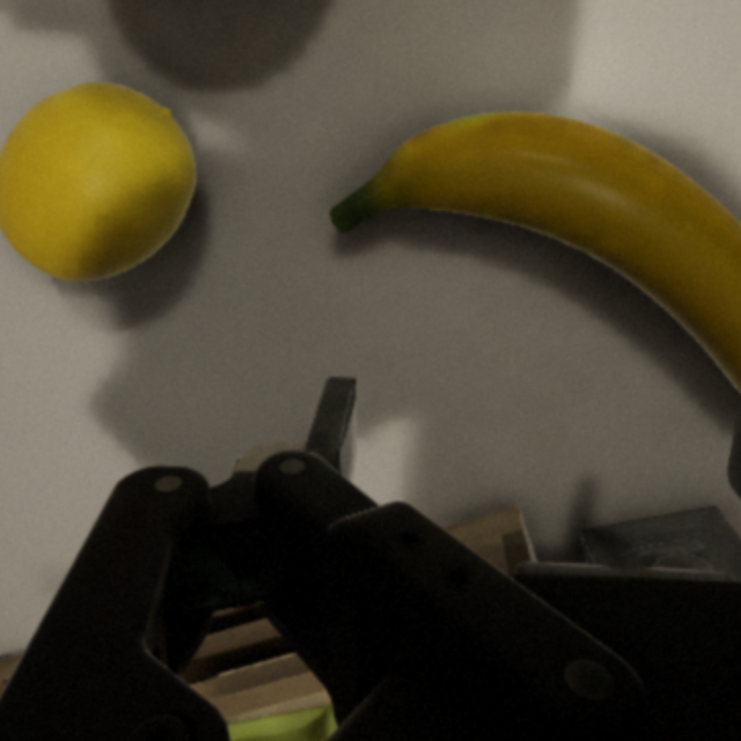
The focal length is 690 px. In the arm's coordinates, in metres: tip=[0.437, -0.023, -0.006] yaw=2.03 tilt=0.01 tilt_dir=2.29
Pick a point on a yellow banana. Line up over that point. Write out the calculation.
Yellow banana: pixel (664, 205)
Going straight down, the gripper lands at: (496, 301)
Error right in the image ≈ 0.041 m
Error up in the image ≈ 0.042 m
Image right, in the arm's axes = (cos(yaw), sin(yaw)) = (cos(2.03), sin(2.03)) = (-0.443, 0.896)
Image up, in the arm's axes = (-sin(yaw), cos(yaw)) = (-0.896, -0.443)
Move = error right × image right + error up × image up = 0.041 × (-0.443, 0.896) + 0.042 × (-0.896, -0.443) = (-0.056, 0.018) m
Target = tip + move = (0.437, -0.023) + (-0.056, 0.018) = (0.381, -0.005) m
Distance to move = √((-0.056)² + 0.018²) = 0.059 m
Lined up before the move (within 0.02 m)? 0.059 ≥ 0.02, so no
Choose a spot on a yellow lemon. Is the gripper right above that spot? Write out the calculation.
Yellow lemon: pixel (86, 166)
Going straight down, the gripper lands at: (496, 301)
Error right in the image ≈ -0.120 m
Error up in the image ≈ 0.047 m
Image right, in the arm's axes = (cos(yaw), sin(yaw)) = (cos(2.03), sin(2.03)) = (-0.443, 0.896)
Image up, in the arm's axes = (-sin(yaw), cos(yaw)) = (-0.896, -0.443)
Move = error right × image right + error up × image up = -0.120 × (-0.443, 0.896) + 0.047 × (-0.896, -0.443) = (0.011, -0.128) m
Target = tip + move = (0.437, -0.023) + (0.011, -0.128) = (0.448, -0.151) m
Distance to move = √(0.011² + (-0.128)²) = 0.128 m
Lined up (within 0.02 m)? 0.128 ≥ 0.02, so no
